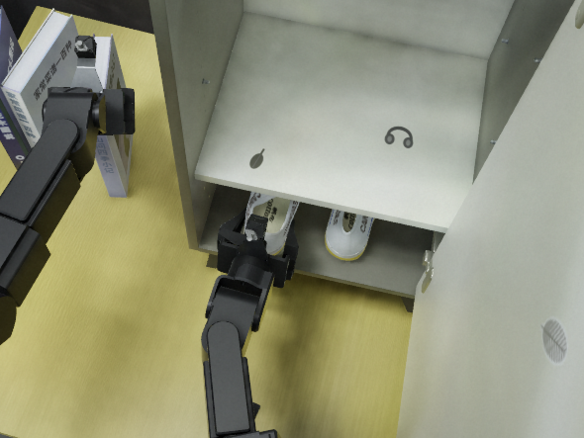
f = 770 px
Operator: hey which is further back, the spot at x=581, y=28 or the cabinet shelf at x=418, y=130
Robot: the cabinet shelf at x=418, y=130
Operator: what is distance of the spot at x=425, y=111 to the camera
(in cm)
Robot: 108.5 centimeters
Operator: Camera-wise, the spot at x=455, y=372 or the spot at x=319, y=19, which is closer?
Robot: the spot at x=455, y=372
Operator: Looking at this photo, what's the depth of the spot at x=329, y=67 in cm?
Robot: 110.8 centimeters
